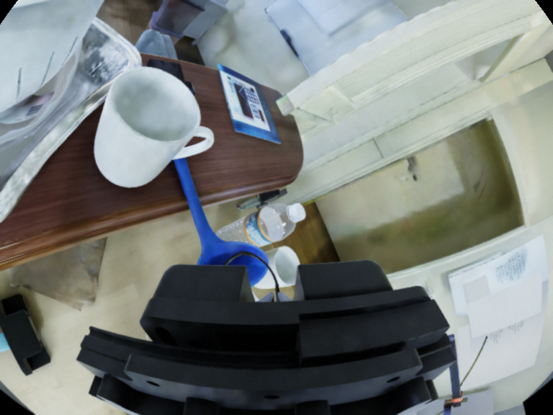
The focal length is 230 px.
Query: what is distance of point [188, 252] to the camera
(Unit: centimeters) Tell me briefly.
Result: Roughly 39.9 centimetres from the viewpoint.
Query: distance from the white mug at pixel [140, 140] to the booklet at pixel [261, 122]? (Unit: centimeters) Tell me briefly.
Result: 33.9 centimetres
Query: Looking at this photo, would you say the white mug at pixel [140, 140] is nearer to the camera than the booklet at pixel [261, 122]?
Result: Yes.
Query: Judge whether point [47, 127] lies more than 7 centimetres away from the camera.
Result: Yes.
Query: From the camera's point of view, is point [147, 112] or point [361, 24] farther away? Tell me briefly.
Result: point [361, 24]
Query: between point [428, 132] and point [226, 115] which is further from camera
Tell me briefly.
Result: Point [428, 132], I'd say.
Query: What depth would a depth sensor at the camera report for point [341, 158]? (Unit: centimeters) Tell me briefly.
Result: Around 162.5 centimetres.
